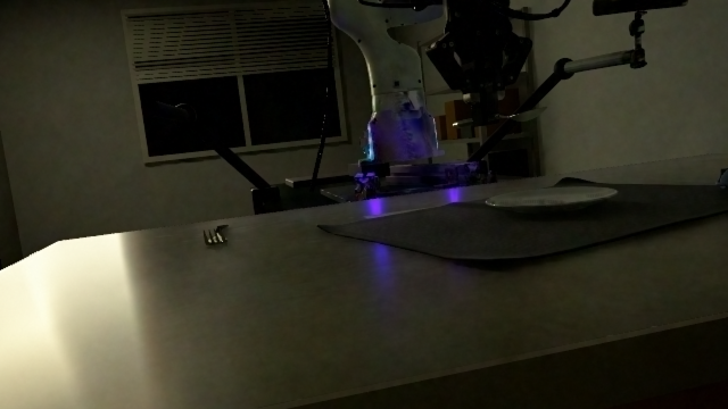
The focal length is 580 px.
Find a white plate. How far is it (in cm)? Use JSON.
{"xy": [549, 206], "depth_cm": 58.6}
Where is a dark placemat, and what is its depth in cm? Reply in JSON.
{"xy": [612, 222], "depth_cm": 53.7}
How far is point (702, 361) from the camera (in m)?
0.279
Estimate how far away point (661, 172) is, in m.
0.933
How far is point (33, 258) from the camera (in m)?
0.743
